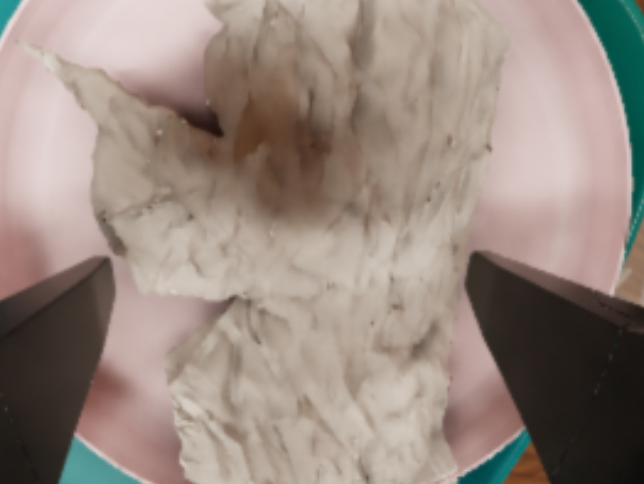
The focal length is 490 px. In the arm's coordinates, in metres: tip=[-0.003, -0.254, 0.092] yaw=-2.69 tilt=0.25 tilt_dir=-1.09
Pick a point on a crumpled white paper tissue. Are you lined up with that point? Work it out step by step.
Crumpled white paper tissue: at (330, 296)
Where the gripper would land: (293, 270)
Error right in the image ≈ 0.010 m
Error up in the image ≈ -0.007 m
Image right, in the arm's axes = (cos(yaw), sin(yaw)) = (cos(-2.69), sin(-2.69)) = (-0.900, -0.436)
Image up, in the arm's axes = (-sin(yaw), cos(yaw)) = (0.436, -0.900)
Move = error right * image right + error up * image up = 0.010 * (-0.900, -0.436) + (-0.007) * (0.436, -0.900) = (-0.012, 0.002) m
Target = tip + move = (-0.003, -0.254) + (-0.012, 0.002) = (-0.015, -0.252) m
Distance to move = sqrt((-0.012)^2 + 0.002^2) = 0.012 m
Lined up (within 0.02 m)? 0.012 < 0.02, so yes
